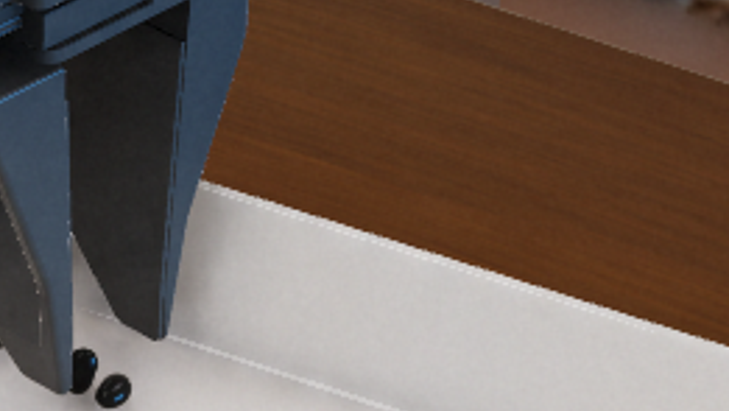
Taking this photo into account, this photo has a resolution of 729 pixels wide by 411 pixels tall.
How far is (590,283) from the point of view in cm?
109.8

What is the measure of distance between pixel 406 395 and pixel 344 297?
0.94 inches

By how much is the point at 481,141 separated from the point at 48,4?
0.644 feet

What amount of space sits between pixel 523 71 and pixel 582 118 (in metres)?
0.024

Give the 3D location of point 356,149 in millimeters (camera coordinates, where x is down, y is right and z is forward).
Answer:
(-12, -2, 1139)

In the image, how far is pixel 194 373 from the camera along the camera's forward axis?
41.58 inches

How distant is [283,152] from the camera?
1137 millimetres

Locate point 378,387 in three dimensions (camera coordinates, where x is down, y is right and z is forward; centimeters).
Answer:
(3.7, 0.3, 104.8)

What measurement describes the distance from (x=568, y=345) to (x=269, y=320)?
66mm

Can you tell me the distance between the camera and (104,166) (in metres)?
1.035

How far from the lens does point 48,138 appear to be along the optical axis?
98.6 centimetres

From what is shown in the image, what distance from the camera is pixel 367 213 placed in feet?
3.665

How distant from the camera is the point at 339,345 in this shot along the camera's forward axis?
1050 mm

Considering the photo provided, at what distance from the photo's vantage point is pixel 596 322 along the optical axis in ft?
3.370

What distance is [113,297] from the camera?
1.047 meters

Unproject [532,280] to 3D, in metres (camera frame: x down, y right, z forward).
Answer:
(0.016, 0.036, 1.098)
